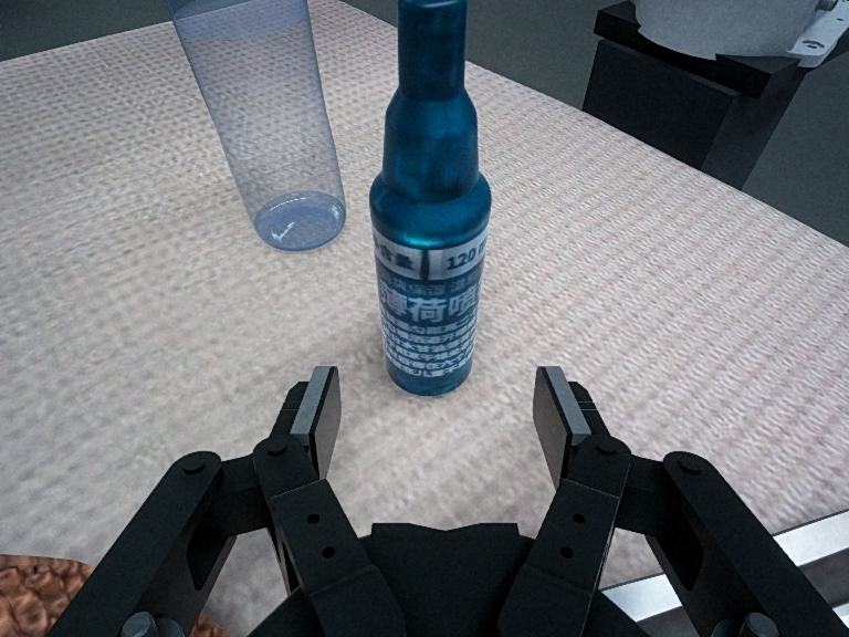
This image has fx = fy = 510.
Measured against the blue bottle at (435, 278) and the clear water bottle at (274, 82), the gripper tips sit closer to the blue bottle.
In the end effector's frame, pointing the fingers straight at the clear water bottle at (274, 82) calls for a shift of 6.7 centimeters left and 9.2 centimeters up.
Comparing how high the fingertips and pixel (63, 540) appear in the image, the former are higher.
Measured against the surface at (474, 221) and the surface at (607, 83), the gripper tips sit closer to the surface at (474, 221).
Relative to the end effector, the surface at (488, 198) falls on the right.
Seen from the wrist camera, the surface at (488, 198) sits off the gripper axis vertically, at 6.0 centimeters up.
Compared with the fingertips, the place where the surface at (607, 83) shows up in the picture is higher.
